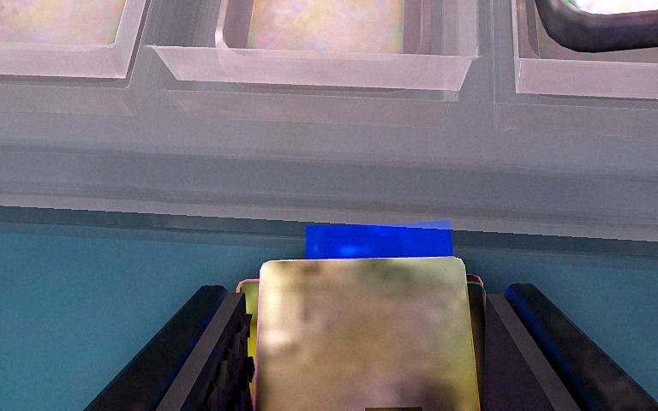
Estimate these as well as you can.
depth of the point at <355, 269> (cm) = 10.0
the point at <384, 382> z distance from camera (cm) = 9.2
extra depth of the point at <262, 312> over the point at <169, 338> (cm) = 2.8
